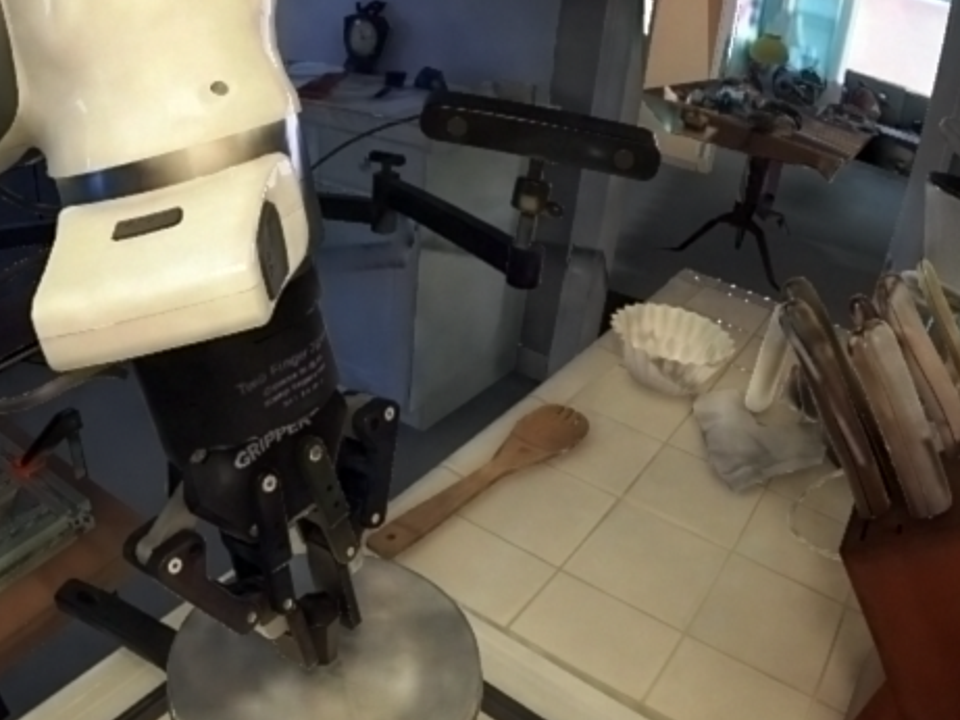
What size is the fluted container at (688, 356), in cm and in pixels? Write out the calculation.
Real size ~ 11.9 cm
Opposite edges: (616, 337), (723, 364)
Size in pixels = sqrt((723 - 616)**2 + (364 - 337)**2) = 110 px
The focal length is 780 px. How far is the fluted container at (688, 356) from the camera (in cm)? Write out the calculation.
Distance from the camera = focal length * real size / size in pixels = 780 * 11.9 / 110 = 84.4 cm
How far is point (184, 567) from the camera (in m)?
0.268
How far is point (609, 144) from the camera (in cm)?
50.5
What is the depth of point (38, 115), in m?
0.208
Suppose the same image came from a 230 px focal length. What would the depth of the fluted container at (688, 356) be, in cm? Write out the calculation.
Distance from the camera = focal length * real size / size in pixels = 230 * 11.9 / 110 = 24.9 cm
